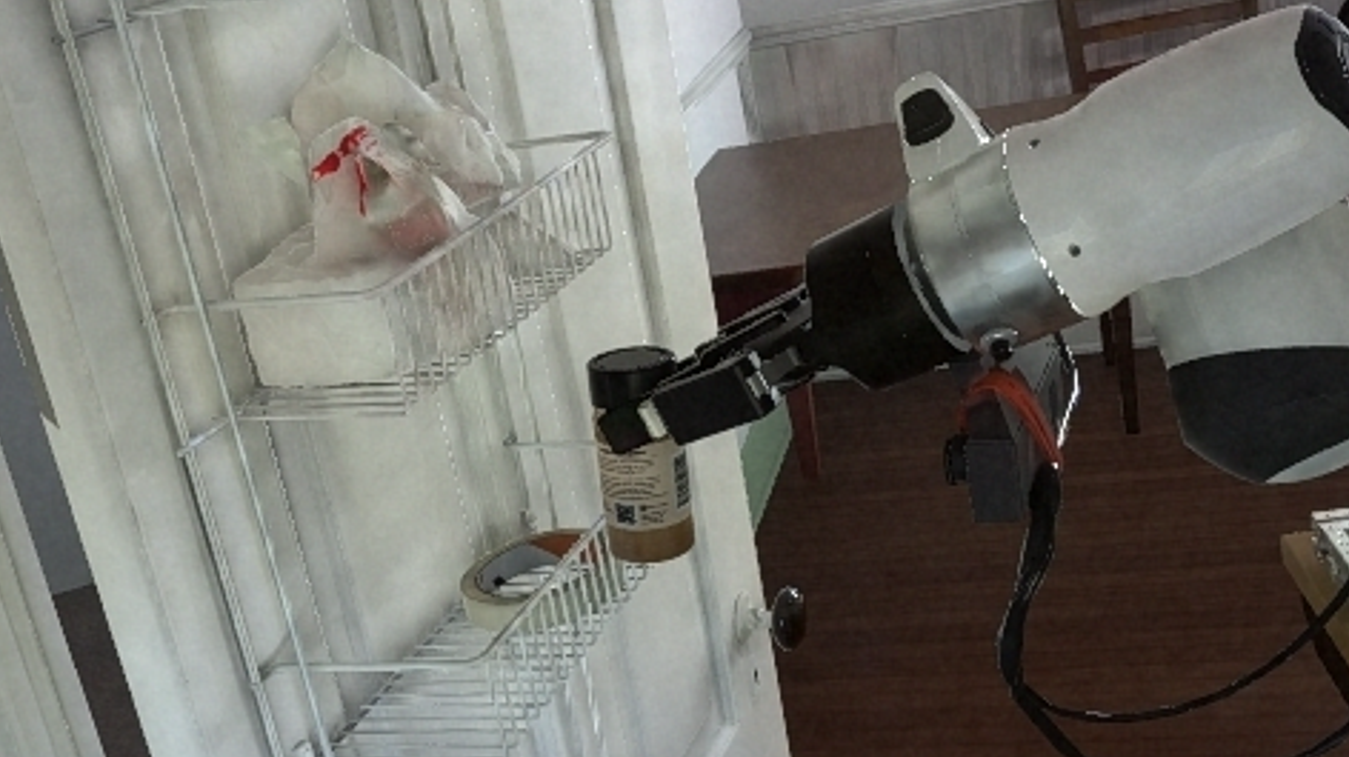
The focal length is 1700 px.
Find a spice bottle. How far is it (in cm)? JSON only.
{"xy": [653, 535], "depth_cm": 84.0}
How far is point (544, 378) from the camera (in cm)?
116.4
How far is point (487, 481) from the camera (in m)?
1.096
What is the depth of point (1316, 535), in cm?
142.1
